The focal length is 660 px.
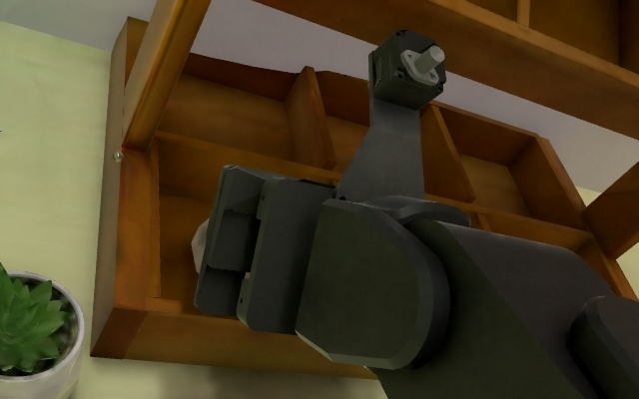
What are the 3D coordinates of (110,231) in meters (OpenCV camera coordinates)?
(-0.112, 0.017, 0.356)

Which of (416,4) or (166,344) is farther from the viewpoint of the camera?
(166,344)

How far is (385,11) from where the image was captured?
0.300m

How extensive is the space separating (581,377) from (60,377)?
0.723ft

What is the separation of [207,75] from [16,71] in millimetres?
142

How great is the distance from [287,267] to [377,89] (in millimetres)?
87

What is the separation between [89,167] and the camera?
422mm

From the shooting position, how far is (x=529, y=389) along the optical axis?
162 mm

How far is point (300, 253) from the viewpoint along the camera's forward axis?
0.282 m

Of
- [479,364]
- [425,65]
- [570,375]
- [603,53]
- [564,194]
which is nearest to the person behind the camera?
[570,375]

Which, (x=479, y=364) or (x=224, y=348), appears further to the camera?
(x=224, y=348)

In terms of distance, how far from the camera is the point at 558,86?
14.03 inches

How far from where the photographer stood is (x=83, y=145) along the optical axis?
432 millimetres

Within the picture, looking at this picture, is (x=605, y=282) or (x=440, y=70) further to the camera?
(x=440, y=70)

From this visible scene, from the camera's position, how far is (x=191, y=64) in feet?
1.703

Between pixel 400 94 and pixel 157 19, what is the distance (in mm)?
149

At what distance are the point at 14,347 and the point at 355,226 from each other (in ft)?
0.509

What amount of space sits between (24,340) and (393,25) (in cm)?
21.4

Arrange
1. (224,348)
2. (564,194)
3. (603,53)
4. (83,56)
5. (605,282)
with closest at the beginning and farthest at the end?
(605,282), (224,348), (603,53), (83,56), (564,194)

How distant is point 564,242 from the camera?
562mm

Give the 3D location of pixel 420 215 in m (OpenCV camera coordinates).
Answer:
(0.038, 0.006, 0.246)

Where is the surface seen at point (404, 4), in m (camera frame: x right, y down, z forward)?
(0.038, -0.086, 0.292)

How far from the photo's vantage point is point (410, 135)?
296mm
